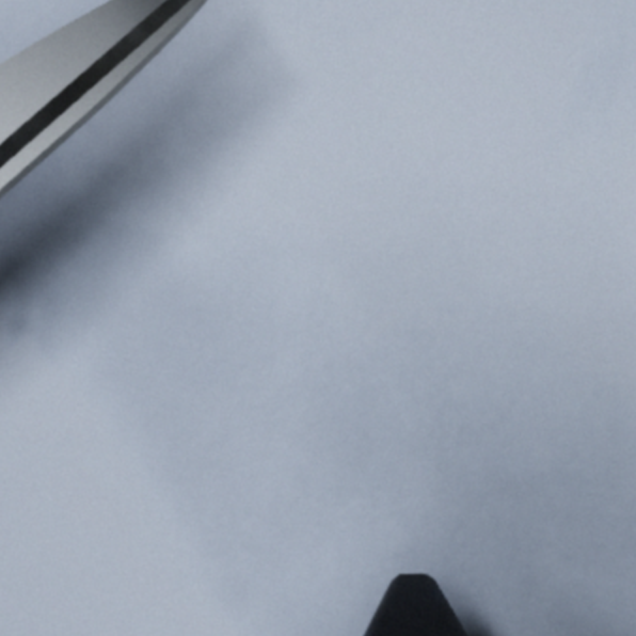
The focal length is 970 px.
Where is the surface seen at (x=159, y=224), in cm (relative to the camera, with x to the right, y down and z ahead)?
(-2.4, -1.4, 15.0)

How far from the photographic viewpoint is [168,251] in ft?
0.488

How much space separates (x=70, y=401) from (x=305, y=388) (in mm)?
34

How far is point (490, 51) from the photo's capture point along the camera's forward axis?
15.2 cm

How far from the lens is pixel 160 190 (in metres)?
0.151

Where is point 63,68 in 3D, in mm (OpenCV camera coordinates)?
(-33, -32, 129)

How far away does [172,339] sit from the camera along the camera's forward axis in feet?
0.477

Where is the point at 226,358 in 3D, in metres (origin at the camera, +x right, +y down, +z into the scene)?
(-0.013, 0.006, 0.144)

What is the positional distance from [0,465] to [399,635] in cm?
7.1

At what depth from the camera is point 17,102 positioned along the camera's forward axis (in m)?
0.128

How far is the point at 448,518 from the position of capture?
13.4cm

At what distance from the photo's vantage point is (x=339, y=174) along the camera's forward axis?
0.150 m

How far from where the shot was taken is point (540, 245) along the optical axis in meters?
0.145

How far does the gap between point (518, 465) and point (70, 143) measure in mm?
84

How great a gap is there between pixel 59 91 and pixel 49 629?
71 mm

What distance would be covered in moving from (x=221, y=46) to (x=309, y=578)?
8.2 cm

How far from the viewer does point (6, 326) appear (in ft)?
0.481
